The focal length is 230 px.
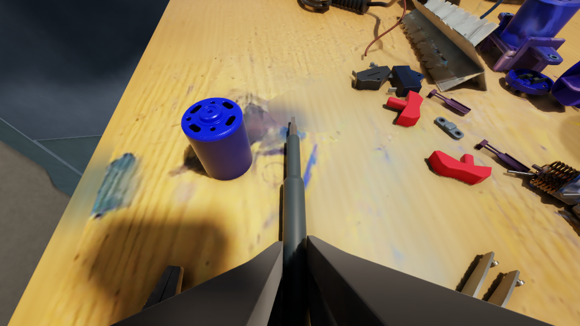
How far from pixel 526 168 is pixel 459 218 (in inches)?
2.05

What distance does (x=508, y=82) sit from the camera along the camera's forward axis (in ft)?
0.522

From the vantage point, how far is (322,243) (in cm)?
7.1

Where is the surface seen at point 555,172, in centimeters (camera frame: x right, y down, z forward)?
(12.7, 0.5, 10.8)

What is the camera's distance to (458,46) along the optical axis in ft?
0.550

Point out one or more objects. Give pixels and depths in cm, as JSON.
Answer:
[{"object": "purple clip", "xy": [451, 103], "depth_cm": 14.9}, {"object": "blue motor can", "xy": [227, 156], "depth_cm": 10.3}, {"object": "red switch button", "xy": [459, 170], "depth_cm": 11.3}, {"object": "tweezers", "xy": [478, 275], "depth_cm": 8.7}, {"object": "black switch", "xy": [366, 80], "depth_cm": 15.5}]

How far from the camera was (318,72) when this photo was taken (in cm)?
17.6

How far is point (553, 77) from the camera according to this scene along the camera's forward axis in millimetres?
170

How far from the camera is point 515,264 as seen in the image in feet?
0.311

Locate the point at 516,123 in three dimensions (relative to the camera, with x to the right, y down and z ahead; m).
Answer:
(0.144, -0.025, 0.143)

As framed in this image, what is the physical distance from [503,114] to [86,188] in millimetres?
252

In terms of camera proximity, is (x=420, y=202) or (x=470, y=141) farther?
(x=470, y=141)

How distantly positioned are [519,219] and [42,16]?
0.701 metres

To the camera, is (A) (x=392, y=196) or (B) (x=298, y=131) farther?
(B) (x=298, y=131)

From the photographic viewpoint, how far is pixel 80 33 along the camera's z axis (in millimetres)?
437

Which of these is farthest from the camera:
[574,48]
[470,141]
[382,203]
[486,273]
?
[574,48]

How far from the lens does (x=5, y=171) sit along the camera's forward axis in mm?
164

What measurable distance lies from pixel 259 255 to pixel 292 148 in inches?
2.62
